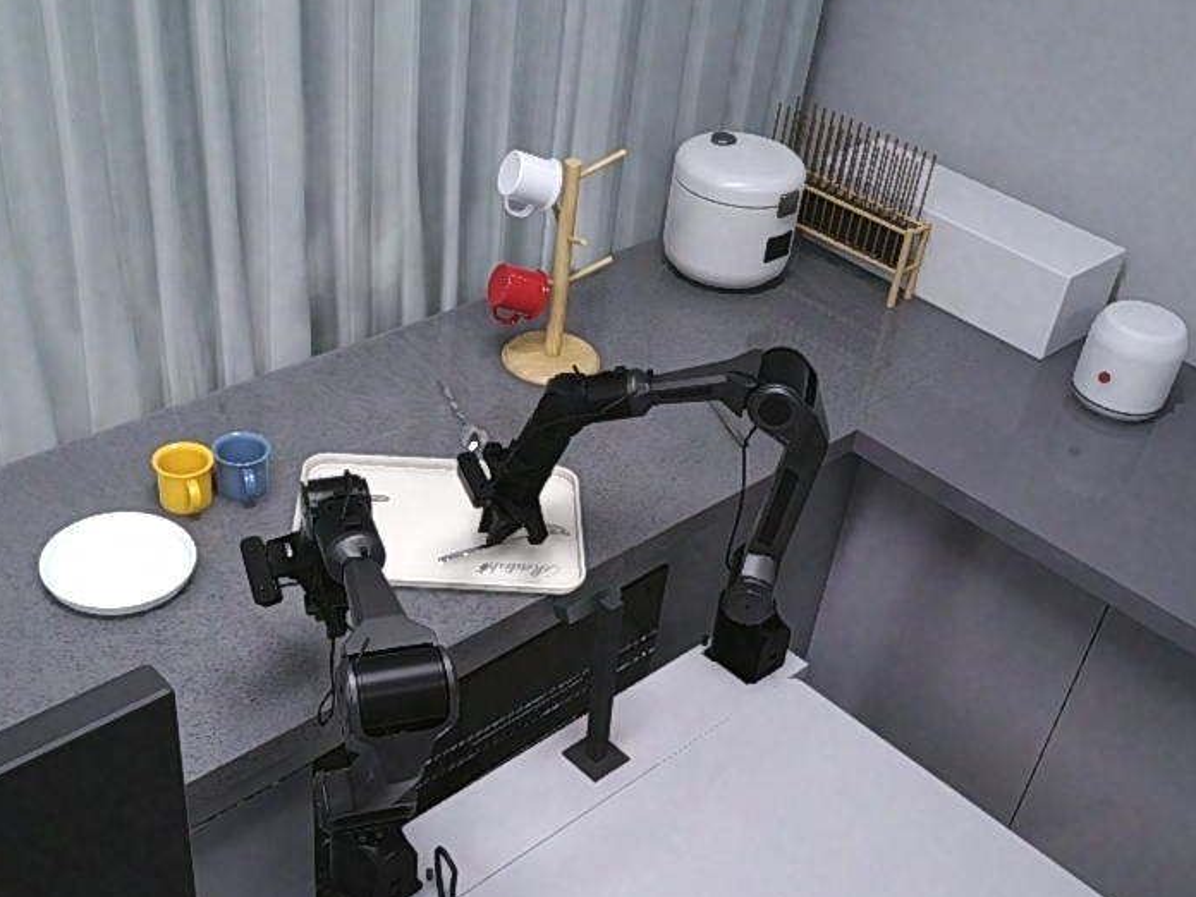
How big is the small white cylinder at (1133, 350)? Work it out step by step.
Actual size ≈ 18.6 cm
Edge pixels: (1107, 417), (1152, 304)
Size in pixels = √((1152 − 1107)² + (417 − 304)²) = 122 px
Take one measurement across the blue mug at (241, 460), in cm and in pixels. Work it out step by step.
Actual size ≈ 9.4 cm
Edge pixels: (241, 431), (241, 501)
Size in pixels = 501 − 431 = 70 px
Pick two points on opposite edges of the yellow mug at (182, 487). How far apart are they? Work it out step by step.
Actual size ≈ 9.2 cm
Edge pixels: (182, 443), (182, 513)
Size in pixels = 513 − 443 = 70 px
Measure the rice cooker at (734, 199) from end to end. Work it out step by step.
Actual size ≈ 26.3 cm
Edge pixels: (720, 286), (746, 134)
Size in pixels = √((746 − 720)² + (286 − 134)²) = 154 px
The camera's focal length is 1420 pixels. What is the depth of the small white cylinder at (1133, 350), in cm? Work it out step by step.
Distance = focal length × actual size ÷ size in pixels = 1420 × 18.6 ÷ 122 = 216.5 cm
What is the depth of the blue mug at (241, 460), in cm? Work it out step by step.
Distance = focal length × actual size ÷ size in pixels = 1420 × 9.4 ÷ 70 = 190.7 cm
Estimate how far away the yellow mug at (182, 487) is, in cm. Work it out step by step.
Distance = focal length × actual size ÷ size in pixels = 1420 × 9.2 ÷ 70 = 186.6 cm
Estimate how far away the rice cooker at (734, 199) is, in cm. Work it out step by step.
Distance = focal length × actual size ÷ size in pixels = 1420 × 26.3 ÷ 154 = 242.5 cm
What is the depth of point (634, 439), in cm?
206.1
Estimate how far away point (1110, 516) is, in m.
2.026
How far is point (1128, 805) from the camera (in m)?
2.184
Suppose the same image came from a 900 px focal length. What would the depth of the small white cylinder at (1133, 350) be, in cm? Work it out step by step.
Distance = focal length × actual size ÷ size in pixels = 900 × 18.6 ÷ 122 = 137.2 cm
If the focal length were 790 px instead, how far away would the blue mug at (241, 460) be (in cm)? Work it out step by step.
Distance = focal length × actual size ÷ size in pixels = 790 × 9.4 ÷ 70 = 106.1 cm
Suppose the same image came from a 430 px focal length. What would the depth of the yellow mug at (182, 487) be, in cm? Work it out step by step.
Distance = focal length × actual size ÷ size in pixels = 430 × 9.2 ÷ 70 = 56.5 cm
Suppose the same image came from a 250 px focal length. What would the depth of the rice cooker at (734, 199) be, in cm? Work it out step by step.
Distance = focal length × actual size ÷ size in pixels = 250 × 26.3 ÷ 154 = 42.7 cm
